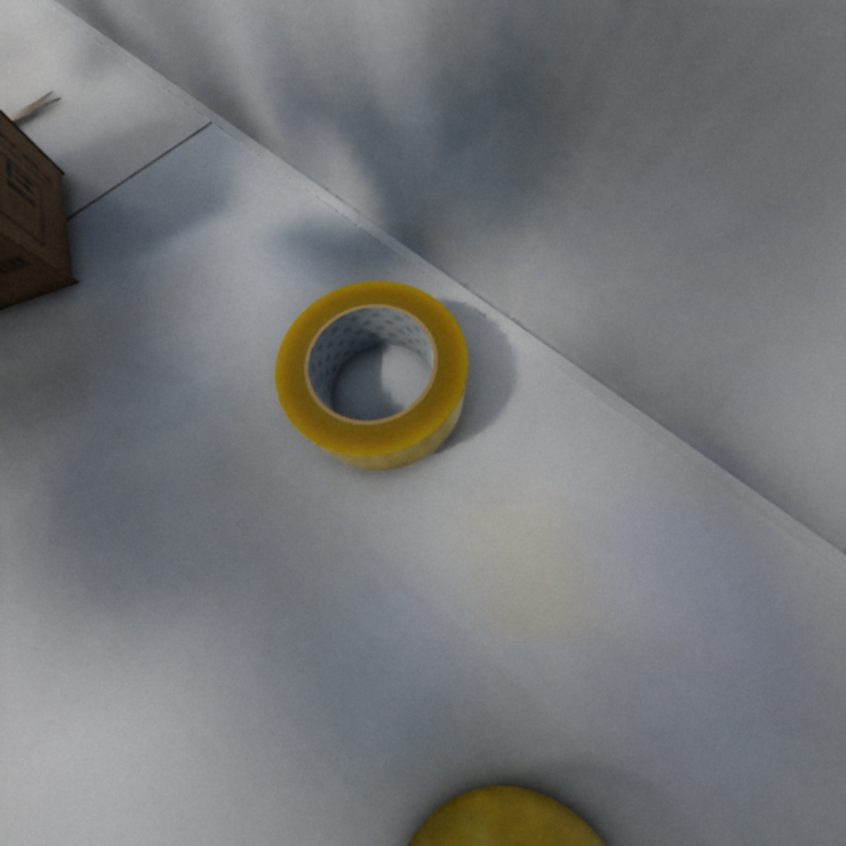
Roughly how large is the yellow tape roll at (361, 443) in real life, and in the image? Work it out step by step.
Real span ≈ 12.3 cm
Opposite edges: (296, 319), (455, 425)
Span in the image = √((455 − 296)² + (425 − 319)²) = 191 px
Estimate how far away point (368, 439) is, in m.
0.191
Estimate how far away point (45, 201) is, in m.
0.299
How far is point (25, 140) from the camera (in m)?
0.302
